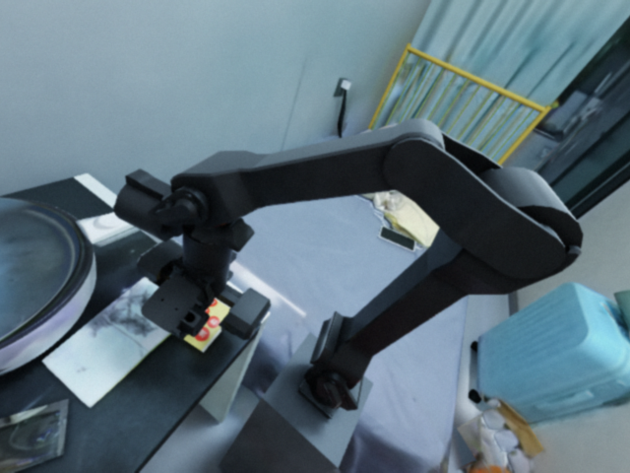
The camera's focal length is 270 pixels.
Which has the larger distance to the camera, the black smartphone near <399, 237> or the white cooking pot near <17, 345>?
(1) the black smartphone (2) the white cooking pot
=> 1
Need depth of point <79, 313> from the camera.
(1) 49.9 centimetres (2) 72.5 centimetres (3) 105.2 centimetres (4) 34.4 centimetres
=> 4
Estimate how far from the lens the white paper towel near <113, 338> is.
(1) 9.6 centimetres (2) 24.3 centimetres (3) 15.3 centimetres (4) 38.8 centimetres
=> 4
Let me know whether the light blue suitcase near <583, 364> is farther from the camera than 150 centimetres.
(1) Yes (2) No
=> 2
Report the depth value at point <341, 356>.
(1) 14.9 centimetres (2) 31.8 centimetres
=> 2
